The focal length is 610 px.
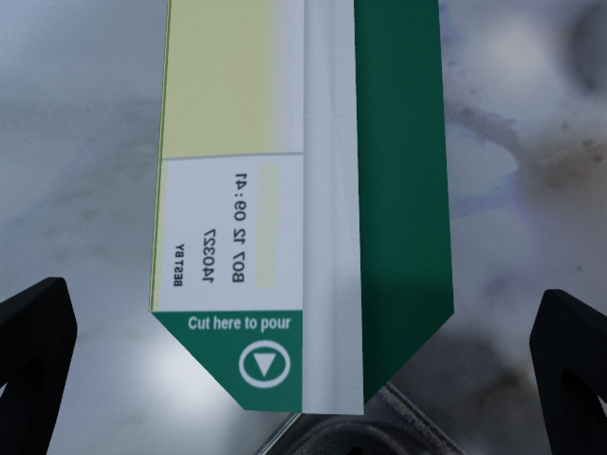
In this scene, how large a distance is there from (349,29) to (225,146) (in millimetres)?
38

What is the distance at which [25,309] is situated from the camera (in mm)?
96

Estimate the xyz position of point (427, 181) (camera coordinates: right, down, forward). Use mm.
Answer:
(27, -10, 131)

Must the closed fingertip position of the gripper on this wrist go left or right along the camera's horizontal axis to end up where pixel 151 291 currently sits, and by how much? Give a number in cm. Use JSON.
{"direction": "left", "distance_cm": 3.1}

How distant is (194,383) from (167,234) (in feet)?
0.542

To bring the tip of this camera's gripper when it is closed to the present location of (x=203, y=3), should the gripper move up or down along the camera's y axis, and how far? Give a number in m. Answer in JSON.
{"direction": "up", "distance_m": 0.066}

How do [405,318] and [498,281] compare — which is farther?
[498,281]

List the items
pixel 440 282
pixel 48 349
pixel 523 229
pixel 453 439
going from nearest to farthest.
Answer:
pixel 48 349 < pixel 440 282 < pixel 453 439 < pixel 523 229

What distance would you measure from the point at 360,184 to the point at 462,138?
0.192 m

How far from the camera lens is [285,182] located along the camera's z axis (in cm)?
12.6

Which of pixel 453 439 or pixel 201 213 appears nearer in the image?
pixel 201 213

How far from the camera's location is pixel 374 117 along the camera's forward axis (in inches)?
5.23

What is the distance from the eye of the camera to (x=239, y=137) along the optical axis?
12.9cm

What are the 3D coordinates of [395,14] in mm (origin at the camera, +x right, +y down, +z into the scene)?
(21, -49, 139)

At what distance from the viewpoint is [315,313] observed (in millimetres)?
118

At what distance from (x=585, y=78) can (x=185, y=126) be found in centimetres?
25.4

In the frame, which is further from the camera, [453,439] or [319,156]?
[453,439]

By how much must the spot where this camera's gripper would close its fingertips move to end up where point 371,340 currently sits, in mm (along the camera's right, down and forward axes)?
(13, 7, 4)

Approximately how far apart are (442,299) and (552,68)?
9.21 inches

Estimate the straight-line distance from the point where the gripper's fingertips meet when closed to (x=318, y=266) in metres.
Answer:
0.009

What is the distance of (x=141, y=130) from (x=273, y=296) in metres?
0.207

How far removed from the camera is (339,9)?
0.445ft

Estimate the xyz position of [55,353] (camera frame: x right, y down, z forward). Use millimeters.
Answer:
(-44, 22, 109)

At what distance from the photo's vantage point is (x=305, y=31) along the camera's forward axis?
135 millimetres

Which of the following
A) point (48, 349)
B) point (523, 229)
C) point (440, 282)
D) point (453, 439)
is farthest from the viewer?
point (523, 229)

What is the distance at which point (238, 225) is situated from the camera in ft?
0.411

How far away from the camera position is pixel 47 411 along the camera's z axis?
106 mm
